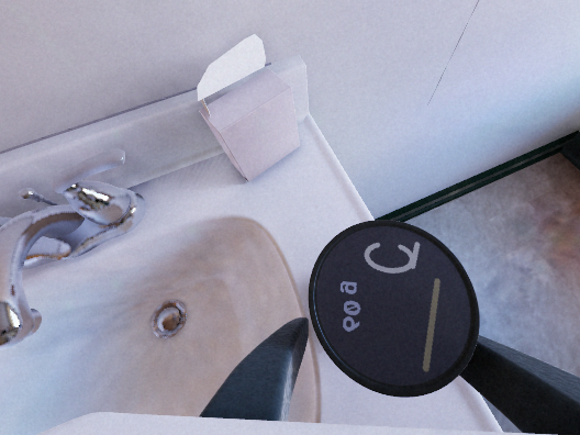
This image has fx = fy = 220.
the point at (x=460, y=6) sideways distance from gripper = right 15.5 cm
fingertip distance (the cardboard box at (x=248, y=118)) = 20.3 cm
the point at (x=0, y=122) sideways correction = left 32.3 cm
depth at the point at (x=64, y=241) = 23.6 cm
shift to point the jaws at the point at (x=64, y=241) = left 30.7 cm, then up 6.0 cm
